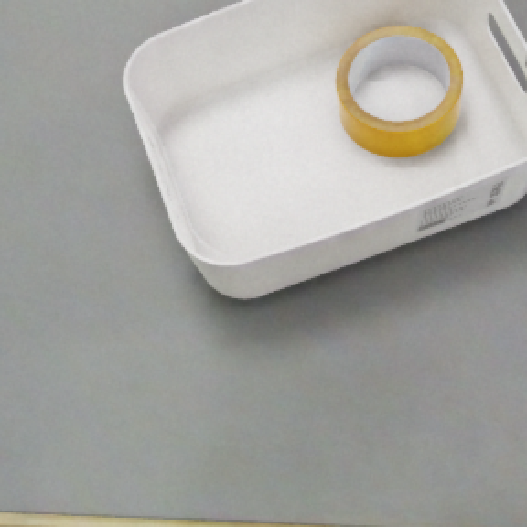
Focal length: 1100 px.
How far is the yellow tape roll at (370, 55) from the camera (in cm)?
85.6
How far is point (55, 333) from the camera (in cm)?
82.4
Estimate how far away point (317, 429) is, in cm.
76.9
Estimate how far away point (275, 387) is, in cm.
78.6
